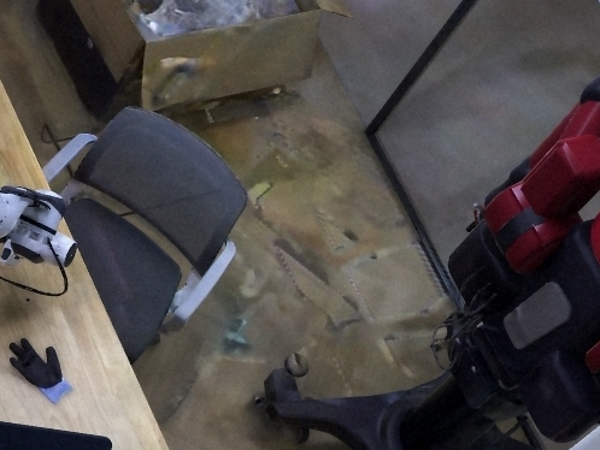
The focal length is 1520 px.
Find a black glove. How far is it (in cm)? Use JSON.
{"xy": [46, 372], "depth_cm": 392.2}
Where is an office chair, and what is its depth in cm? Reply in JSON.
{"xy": [122, 255], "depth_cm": 451.4}
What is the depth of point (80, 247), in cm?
446.4
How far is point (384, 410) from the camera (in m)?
4.900
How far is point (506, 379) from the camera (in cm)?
423.7
